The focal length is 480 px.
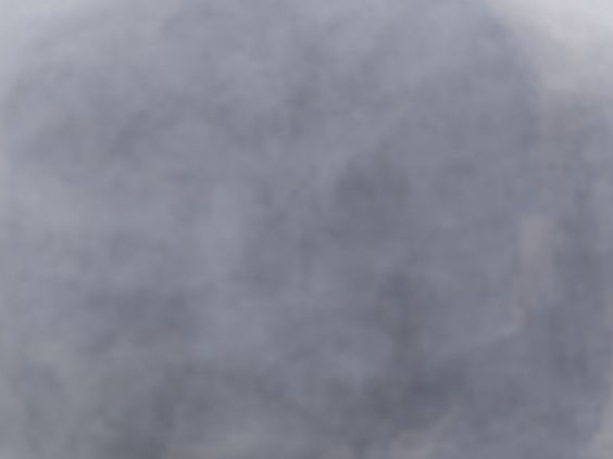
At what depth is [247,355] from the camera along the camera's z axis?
0.019 m

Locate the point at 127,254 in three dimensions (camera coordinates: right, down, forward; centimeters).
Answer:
(-0.7, 0.1, 2.0)

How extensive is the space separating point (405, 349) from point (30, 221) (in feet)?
0.055

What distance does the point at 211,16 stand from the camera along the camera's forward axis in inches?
0.96

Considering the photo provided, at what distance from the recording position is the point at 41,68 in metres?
0.023

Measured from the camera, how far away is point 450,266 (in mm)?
20

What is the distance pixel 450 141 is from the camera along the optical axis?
0.072 feet

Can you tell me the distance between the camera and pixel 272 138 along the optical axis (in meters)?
0.021

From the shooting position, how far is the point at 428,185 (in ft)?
0.069

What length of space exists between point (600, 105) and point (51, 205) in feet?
0.087

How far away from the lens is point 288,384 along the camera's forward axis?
0.062ft

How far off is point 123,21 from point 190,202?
0.43 inches

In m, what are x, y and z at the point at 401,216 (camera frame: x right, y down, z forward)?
(0.004, -0.001, 0.020)

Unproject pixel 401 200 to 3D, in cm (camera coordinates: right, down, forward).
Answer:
(0.4, -0.1, 2.1)

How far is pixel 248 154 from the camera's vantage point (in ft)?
0.068

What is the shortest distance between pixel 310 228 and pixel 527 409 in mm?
12
